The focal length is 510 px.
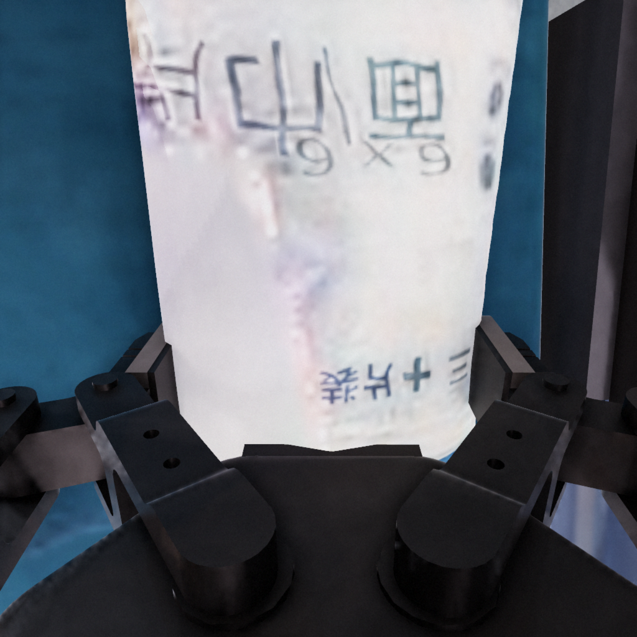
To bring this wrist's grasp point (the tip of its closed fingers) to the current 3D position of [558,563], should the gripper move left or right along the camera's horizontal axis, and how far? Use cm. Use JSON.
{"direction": "right", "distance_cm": 2.8}

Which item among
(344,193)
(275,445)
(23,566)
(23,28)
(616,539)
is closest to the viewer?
(275,445)

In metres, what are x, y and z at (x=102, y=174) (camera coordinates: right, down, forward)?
(-0.061, -0.041, 0.145)

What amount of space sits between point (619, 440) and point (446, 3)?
9.8 centimetres

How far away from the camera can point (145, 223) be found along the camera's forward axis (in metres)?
0.149

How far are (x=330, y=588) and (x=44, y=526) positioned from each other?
0.137m

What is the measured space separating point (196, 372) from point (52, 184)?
0.070m

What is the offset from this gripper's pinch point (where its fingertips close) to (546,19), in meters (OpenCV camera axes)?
(0.067, -0.098, 0.002)

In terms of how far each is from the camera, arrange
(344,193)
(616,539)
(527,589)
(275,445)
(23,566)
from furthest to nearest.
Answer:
(616,539) → (23,566) → (344,193) → (275,445) → (527,589)

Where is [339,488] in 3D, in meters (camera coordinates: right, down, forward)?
(0.003, 0.026, 0.079)

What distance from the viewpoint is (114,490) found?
0.089 meters

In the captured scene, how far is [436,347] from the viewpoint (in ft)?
0.428

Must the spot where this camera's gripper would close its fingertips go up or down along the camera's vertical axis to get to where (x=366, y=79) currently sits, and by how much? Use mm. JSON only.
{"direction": "up", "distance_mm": 58}

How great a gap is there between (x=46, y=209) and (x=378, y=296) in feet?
0.318

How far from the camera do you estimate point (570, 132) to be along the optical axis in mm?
189

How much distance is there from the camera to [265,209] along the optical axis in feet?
0.366

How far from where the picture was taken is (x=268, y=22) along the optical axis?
0.104 metres

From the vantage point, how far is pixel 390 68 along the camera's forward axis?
0.110 meters

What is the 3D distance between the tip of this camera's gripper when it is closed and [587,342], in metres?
0.099

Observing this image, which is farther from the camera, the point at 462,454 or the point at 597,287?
the point at 597,287

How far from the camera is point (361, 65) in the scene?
10.9 centimetres

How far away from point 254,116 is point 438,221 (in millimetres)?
48

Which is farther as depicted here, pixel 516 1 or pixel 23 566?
pixel 23 566

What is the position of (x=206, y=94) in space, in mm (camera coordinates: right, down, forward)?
(-23, -46, 106)

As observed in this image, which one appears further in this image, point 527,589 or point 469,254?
point 469,254

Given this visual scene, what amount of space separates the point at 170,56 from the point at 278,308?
5.7 centimetres

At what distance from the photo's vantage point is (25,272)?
0.147 meters
